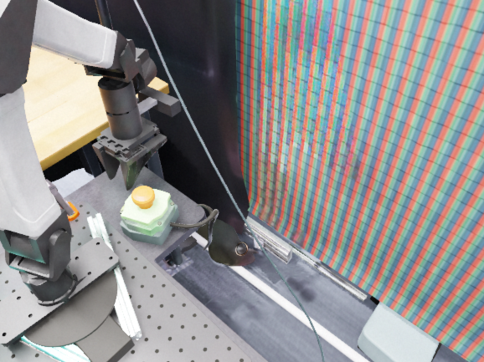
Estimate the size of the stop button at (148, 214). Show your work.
True span ≈ 10.5 cm
Edges: (134, 240), (162, 190)
Apparent span = sqrt((162 - 134)^2 + (240 - 190)^2) = 57 px
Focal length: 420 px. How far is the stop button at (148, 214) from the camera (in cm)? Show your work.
Distance = focal length * true span / apparent span = 420 * 10.5 / 57 = 77.4 cm
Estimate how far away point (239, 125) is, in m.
1.424
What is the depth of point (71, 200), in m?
0.853
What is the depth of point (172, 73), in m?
1.303
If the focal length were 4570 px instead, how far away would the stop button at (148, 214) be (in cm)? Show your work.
Distance = focal length * true span / apparent span = 4570 * 10.5 / 57 = 841.8 cm
